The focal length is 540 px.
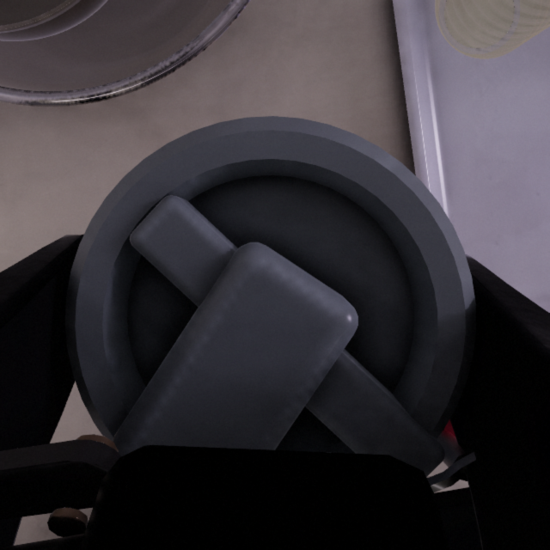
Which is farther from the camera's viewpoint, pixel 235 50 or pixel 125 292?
pixel 235 50

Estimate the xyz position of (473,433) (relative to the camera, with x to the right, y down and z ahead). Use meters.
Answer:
(0.037, 0.030, 0.102)

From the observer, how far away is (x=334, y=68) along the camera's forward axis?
30.5cm

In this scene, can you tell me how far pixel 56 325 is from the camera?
103 millimetres

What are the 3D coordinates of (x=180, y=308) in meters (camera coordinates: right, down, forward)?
(-0.019, 0.007, 0.108)

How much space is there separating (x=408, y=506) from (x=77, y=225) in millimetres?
316

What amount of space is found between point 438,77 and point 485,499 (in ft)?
0.852

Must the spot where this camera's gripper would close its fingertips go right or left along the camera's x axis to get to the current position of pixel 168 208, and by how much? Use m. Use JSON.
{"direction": "left", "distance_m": 0.018}

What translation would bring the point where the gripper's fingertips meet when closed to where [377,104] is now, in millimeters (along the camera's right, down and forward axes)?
(59, -99, 182)

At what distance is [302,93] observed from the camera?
307mm

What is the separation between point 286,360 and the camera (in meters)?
0.094

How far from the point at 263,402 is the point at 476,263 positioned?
2.18 inches

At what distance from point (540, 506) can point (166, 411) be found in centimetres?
6.0

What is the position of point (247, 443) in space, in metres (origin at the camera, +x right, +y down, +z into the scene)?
(-0.005, 0.030, 0.095)

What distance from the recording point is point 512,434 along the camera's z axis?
0.285 ft

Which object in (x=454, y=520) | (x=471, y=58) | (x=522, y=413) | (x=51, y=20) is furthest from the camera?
(x=454, y=520)

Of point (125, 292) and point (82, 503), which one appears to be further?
point (125, 292)

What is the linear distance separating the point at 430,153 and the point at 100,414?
25.2 centimetres

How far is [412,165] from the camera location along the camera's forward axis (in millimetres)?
311

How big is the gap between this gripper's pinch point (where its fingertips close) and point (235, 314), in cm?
3.3

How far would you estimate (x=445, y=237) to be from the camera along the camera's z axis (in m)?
0.097

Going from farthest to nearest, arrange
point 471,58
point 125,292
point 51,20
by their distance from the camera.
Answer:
point 471,58 > point 51,20 > point 125,292

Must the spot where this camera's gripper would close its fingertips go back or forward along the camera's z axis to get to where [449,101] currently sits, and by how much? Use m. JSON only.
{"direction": "forward", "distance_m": 0.178}

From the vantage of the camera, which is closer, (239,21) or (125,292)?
(125,292)

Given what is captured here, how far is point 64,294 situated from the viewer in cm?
10.5

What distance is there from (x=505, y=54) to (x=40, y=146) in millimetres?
267

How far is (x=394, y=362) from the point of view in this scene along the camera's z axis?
0.355 feet
